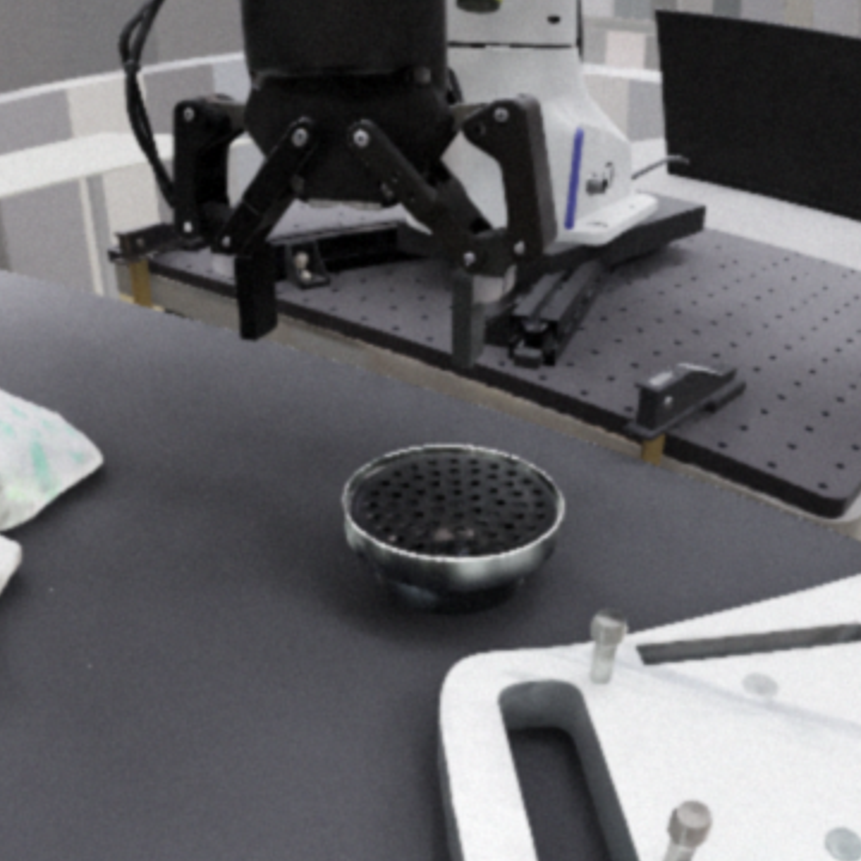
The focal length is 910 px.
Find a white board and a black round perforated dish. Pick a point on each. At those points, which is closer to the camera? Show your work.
White board: at (835, 819), depth ~ 23.2 cm
Black round perforated dish: at (484, 544), depth ~ 33.9 cm
Compare the depths: 23.2 < 33.9
Closer to the camera: white board
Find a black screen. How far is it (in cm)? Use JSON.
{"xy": [828, 118], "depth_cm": 90.4}
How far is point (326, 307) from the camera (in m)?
0.641
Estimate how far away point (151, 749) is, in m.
0.305
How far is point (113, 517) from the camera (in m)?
0.432
